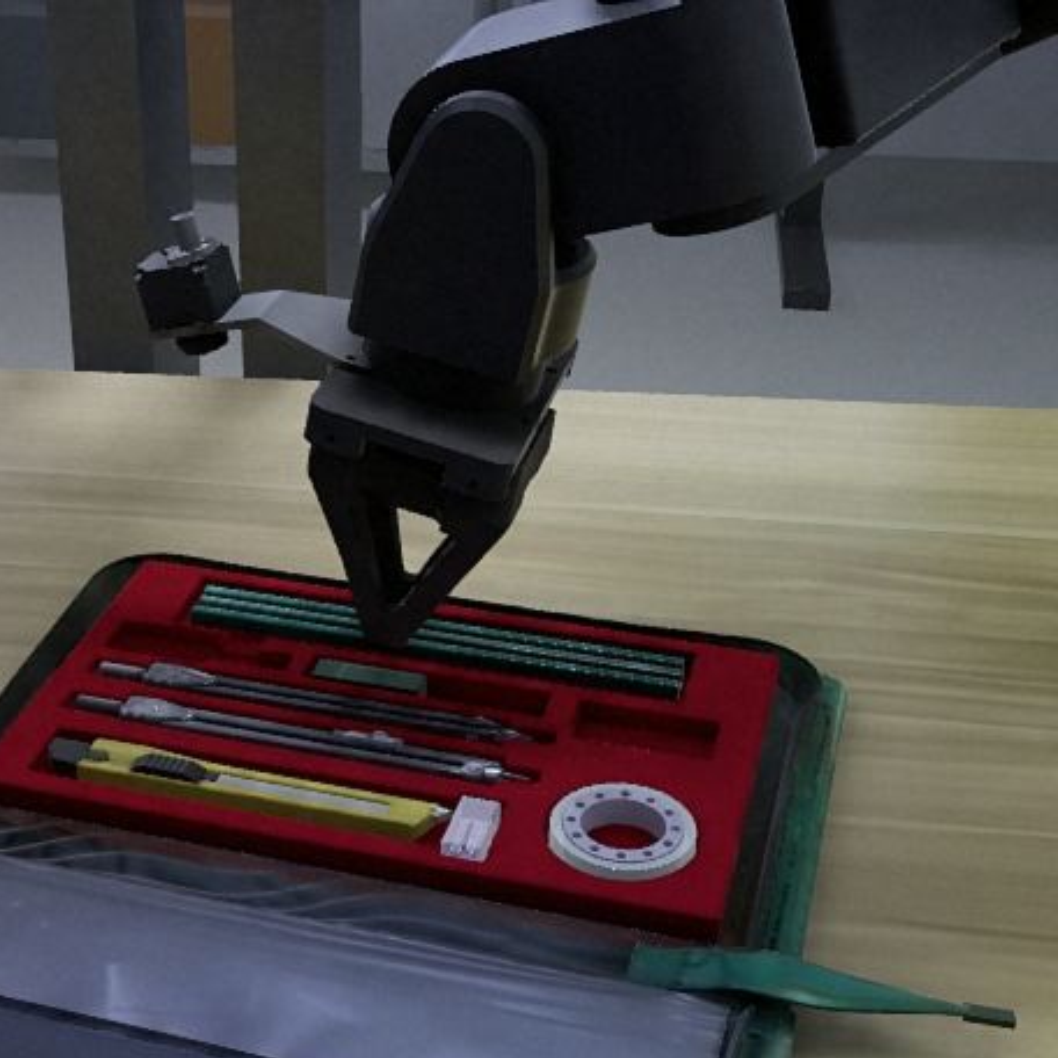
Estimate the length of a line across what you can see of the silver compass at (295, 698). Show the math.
Actual size: about 15.4 cm
Opposite edges: (100, 665), (533, 739)
Size in pixels = sqrt((533 - 100)^2 + (739 - 665)^2) = 439 px
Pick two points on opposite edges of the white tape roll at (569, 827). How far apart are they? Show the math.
Actual size: about 4.4 cm
Opposite edges: (550, 831), (695, 831)
Size in pixels = 695 - 550 = 145 px
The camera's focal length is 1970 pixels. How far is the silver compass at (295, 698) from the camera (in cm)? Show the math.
Depth = focal length * actual size / size in pixels = 1970 * 15.4 / 439 = 69.1 cm
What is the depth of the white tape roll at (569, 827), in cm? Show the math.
Depth = focal length * actual size / size in pixels = 1970 * 4.4 / 145 = 59.8 cm
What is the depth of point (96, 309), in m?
1.028
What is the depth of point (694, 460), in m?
0.866
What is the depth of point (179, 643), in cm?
71.4
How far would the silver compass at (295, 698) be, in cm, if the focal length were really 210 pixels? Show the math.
Depth = focal length * actual size / size in pixels = 210 * 15.4 / 439 = 7.4 cm
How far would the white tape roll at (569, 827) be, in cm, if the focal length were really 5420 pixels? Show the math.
Depth = focal length * actual size / size in pixels = 5420 * 4.4 / 145 = 164.5 cm
